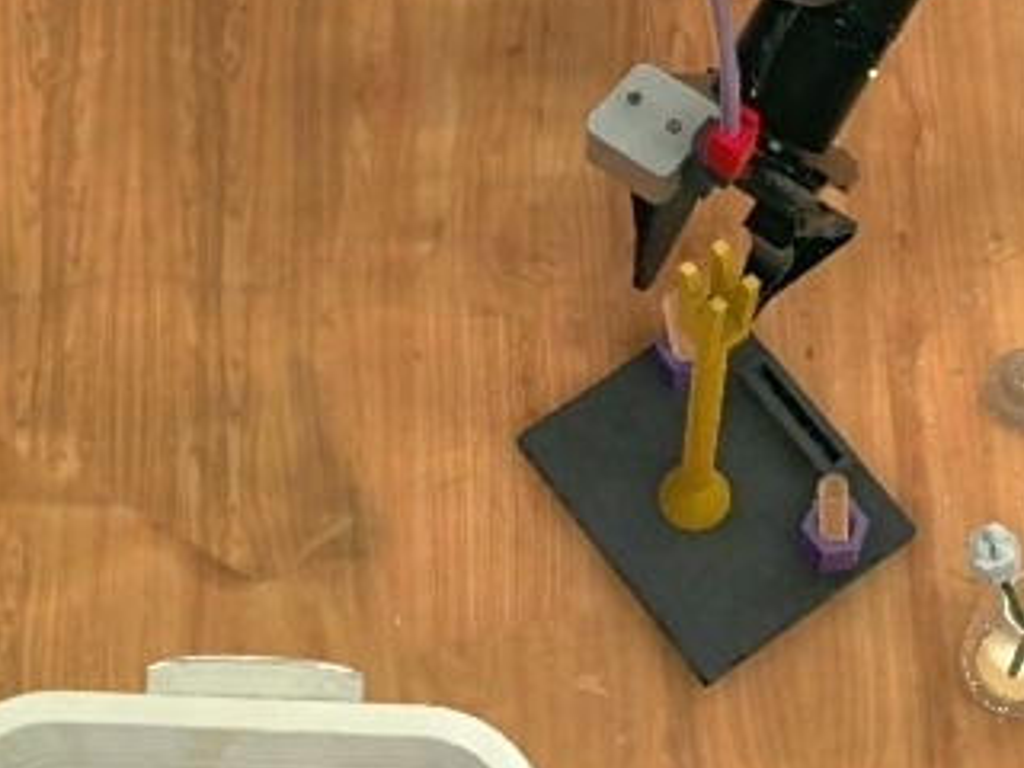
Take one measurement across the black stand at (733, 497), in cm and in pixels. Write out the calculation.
Physical size ≈ 14.5 cm
Edges: (633, 358), (815, 611)
Apparent size = √((815 - 633)² + (611 - 358)²) = 312 px
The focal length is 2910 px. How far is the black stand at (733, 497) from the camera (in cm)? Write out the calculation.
Depth = focal length × physical size / apparent size = 2910 × 14.5 / 312 = 135.2 cm
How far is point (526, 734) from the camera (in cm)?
127.0
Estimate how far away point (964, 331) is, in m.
1.368
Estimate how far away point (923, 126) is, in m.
1.417
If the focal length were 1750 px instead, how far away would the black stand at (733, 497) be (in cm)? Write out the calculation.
Depth = focal length × physical size / apparent size = 1750 × 14.5 / 312 = 81.3 cm
